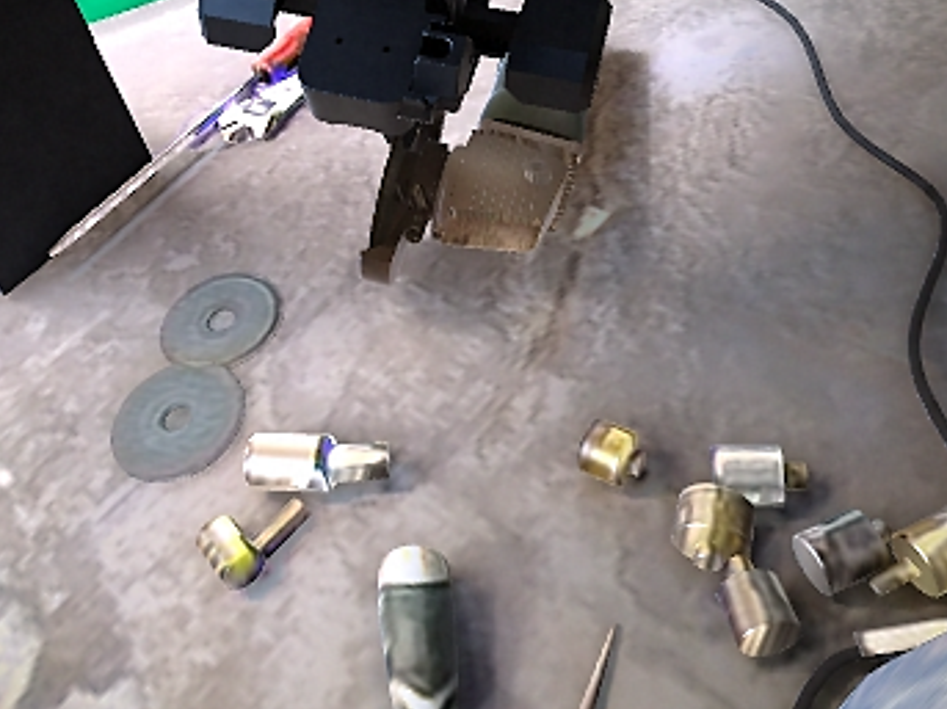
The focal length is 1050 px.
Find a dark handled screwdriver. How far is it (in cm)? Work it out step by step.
Pixel: (412, 677)
Edge pixels: (384, 643), (455, 640)
Span in the image = √((455 − 384)² + (643 − 640)²) = 71 px
True span ≈ 3.0 cm
Distance = focal length × true span ÷ span in the image = 1050 × 3.0 ÷ 71 = 44.4 cm
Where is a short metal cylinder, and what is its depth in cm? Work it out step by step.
Pixel: (854, 544)
Edge pixels: (803, 570), (888, 527)
Span in the image = √((888 − 803)² + (570 − 527)²) = 95 px
True span ≈ 3.8 cm
Distance = focal length × true span ÷ span in the image = 1050 × 3.8 ÷ 95 = 42.0 cm
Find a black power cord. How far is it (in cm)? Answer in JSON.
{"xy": [942, 249], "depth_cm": 53.5}
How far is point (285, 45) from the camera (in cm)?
80.1
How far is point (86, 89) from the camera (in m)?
0.699
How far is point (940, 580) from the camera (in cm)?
40.8
